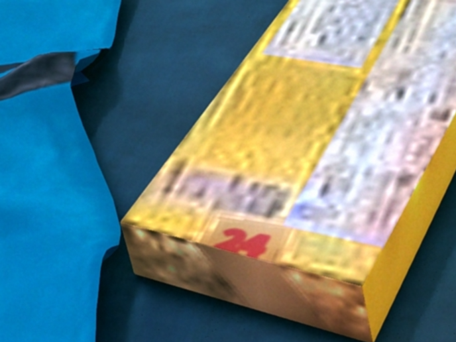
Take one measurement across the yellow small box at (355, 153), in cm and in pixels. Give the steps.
Actual size ~ 7.7 cm
Endpoints: (221, 89), (444, 195)
Size in pixels = sqrt((444 - 221)**2 + (195 - 89)**2) = 247 px
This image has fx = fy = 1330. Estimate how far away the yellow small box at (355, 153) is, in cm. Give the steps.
Distance = focal length * actual size / size in pixels = 1330 * 7.7 / 247 = 41.5 cm
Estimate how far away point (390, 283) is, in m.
0.368
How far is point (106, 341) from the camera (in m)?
0.371
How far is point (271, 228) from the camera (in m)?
0.366
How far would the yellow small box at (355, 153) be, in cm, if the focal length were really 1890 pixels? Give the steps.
Distance = focal length * actual size / size in pixels = 1890 * 7.7 / 247 = 58.9 cm
